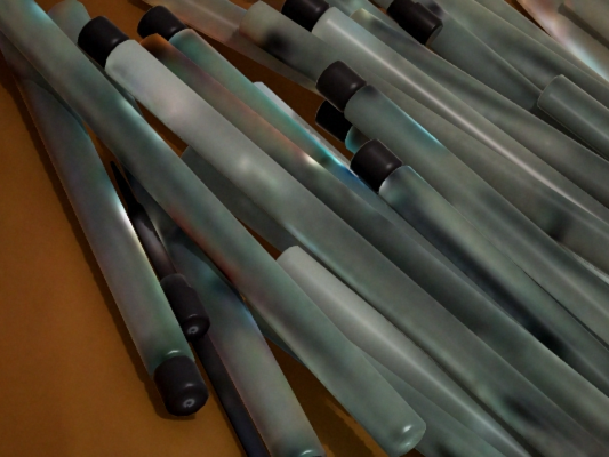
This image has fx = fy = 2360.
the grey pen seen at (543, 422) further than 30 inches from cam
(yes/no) no
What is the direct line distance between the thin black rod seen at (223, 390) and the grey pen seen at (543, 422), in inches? They're about 2.5 inches apart.
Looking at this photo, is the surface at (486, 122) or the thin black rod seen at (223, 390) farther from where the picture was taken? The more distant is the surface at (486, 122).
